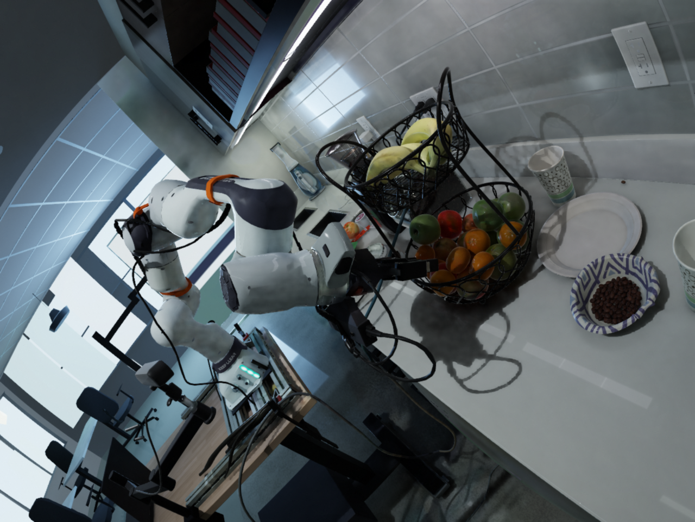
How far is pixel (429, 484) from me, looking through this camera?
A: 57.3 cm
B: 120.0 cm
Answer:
B
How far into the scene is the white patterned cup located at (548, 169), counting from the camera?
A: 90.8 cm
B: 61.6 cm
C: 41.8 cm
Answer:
B
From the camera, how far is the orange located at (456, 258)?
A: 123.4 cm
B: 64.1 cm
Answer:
B
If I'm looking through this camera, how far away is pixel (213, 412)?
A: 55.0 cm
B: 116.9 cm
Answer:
A
